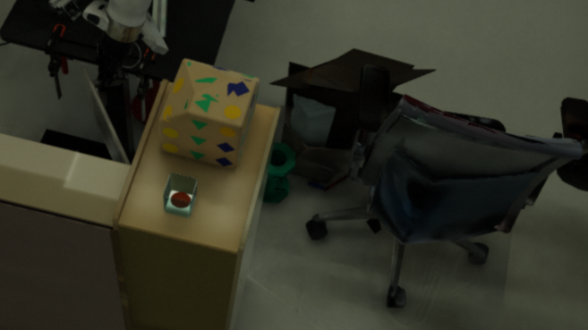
Q1. Please report the distance between the lens and the microwave door at (107, 129). Use meters. Leave out the unit.
A1. 1.86

Q2. Distance from the spot at pixel (253, 61) to the glass at (188, 183)? Use meters. Leave out the unit.
A2. 1.58

Q3. Distance, the spot at pixel (245, 107) to the microwave door at (107, 129)? Use meters. Leave out the unit.
A3. 0.40

Q4. Of the office chair at (450, 174) and the glass at (188, 183), which lies nearer to the camera?
A4. glass

Q5. please estimate depth for the spot at pixel (488, 147)
Use meters. Leave out the unit.
A5. 1.96

Q6. From where this photo was taken, how far away is the spot at pixel (253, 61)? Use meters. Leave out the unit.
A6. 3.21

